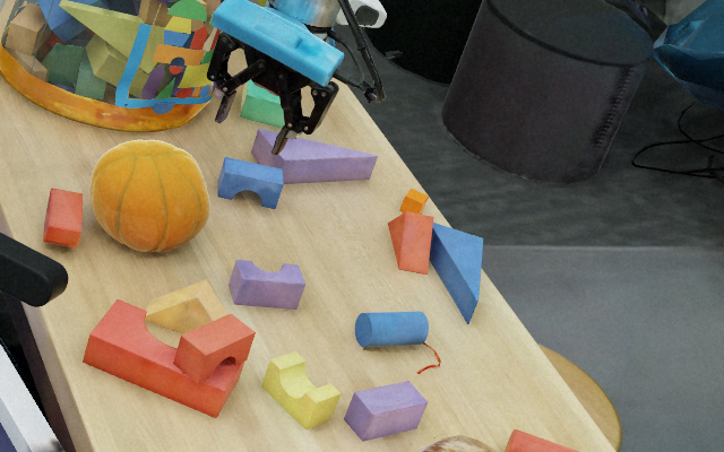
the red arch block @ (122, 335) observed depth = 1.56 meters
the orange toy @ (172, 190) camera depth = 1.72 meters
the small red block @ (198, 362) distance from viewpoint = 1.52 meters
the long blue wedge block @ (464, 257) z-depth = 1.90 meters
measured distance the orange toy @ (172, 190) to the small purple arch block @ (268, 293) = 0.16 meters
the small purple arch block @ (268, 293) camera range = 1.73 meters
